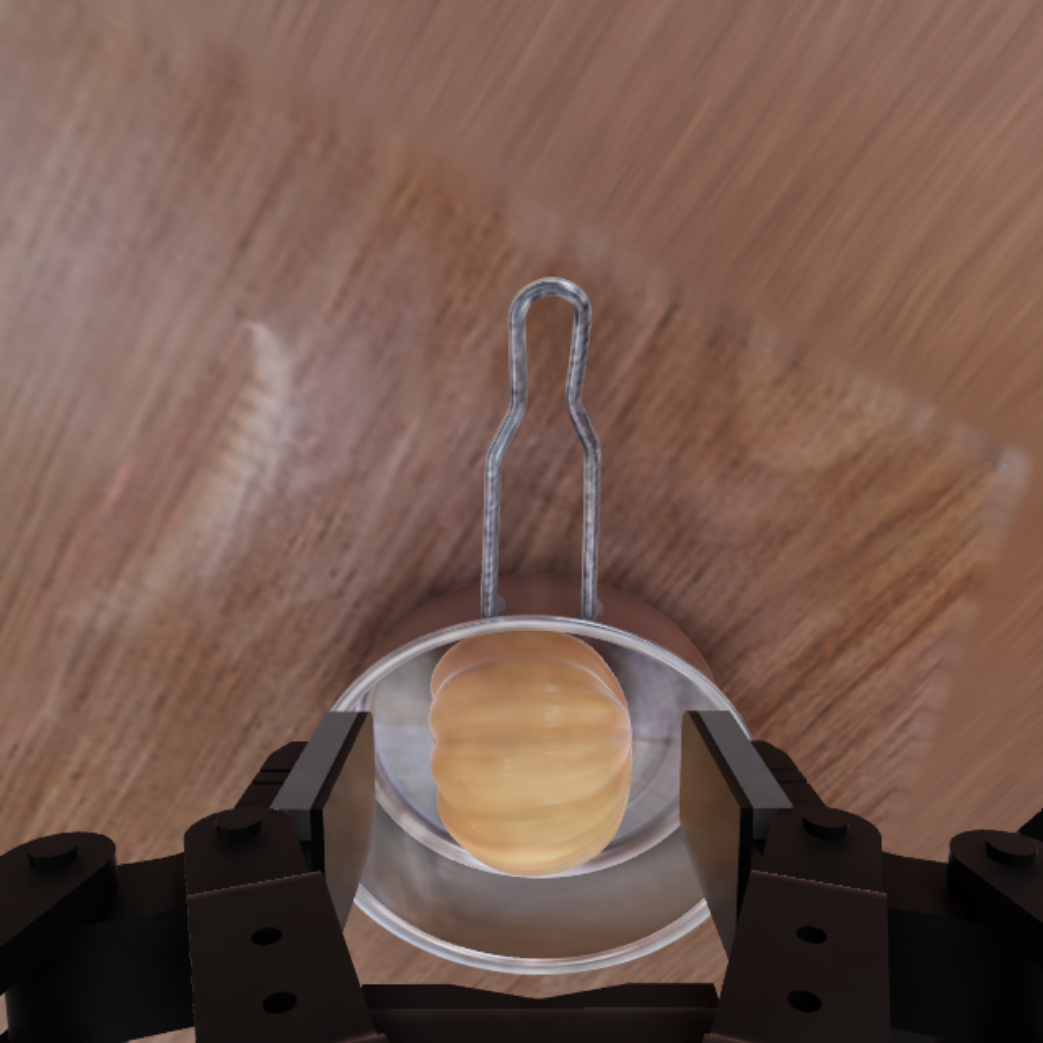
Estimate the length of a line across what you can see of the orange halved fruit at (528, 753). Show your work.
True size ≈ 4.6 cm
Edges: (430, 753), (631, 753)
Size in the image = 631 - 430 = 201 px
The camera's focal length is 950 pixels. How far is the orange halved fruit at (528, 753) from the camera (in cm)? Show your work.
Distance = focal length * true size / size in the image = 950 * 4.6 / 201 = 21.7 cm
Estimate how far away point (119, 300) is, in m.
0.192
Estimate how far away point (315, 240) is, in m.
0.186
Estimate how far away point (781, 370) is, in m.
0.194
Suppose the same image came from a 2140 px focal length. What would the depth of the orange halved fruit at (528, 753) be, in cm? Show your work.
Distance = focal length * true size / size in the image = 2140 * 4.6 / 201 = 49.0 cm
